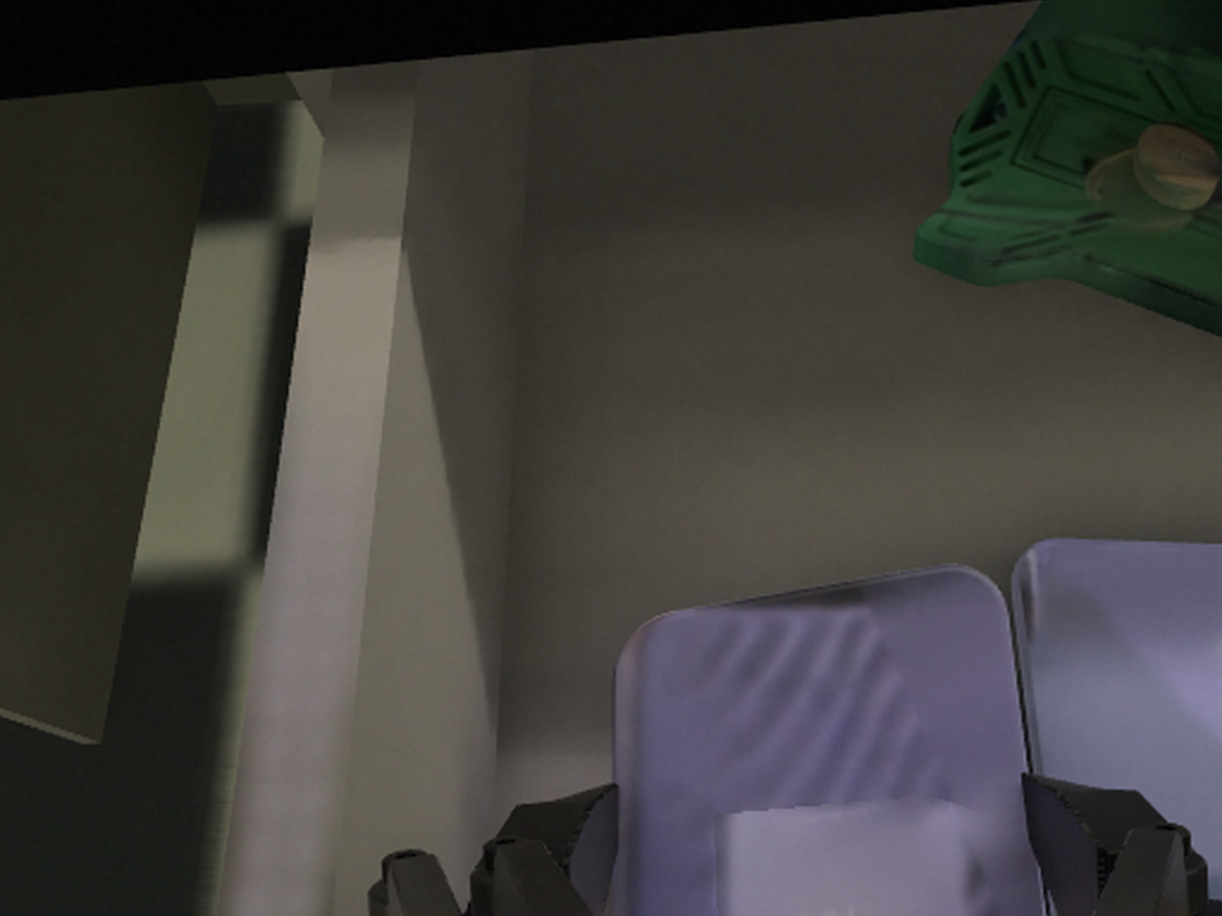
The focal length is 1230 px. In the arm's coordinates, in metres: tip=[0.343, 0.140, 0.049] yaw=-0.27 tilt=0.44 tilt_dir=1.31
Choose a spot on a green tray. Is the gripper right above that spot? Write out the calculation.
Green tray: pixel (1175, 182)
Going straight down, the gripper lands at: (815, 813)
Gap right in the picture ≈ 0.092 m
Gap up in the picture ≈ 0.141 m
Picture right, in the arm's axes = (cos(yaw), sin(yaw)) = (cos(-0.27), sin(-0.27)) = (0.964, -0.267)
Picture up, in the arm's axes = (-sin(yaw), cos(yaw)) = (0.267, 0.964)
Move = gap right * picture right + gap up * picture up = 0.092 * (0.964, -0.267) + 0.141 * (0.267, 0.964) = (0.126, 0.111) m
Goal = tip + move = (0.343, 0.140) + (0.126, 0.111) = (0.469, 0.251) m
Length of the move = sqrt(0.126^2 + 0.111^2) = 0.168 m
Lined up (within 0.02 m)? 0.168 >= 0.02, so no
